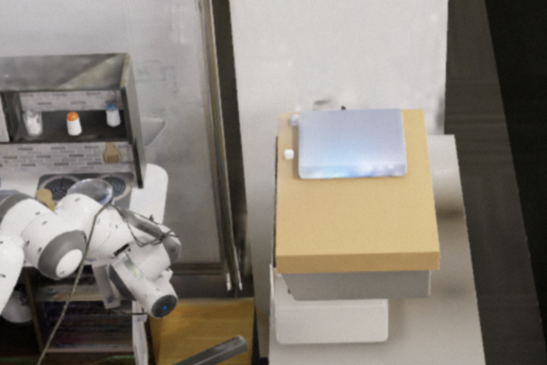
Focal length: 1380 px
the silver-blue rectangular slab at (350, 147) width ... 0.8 ft
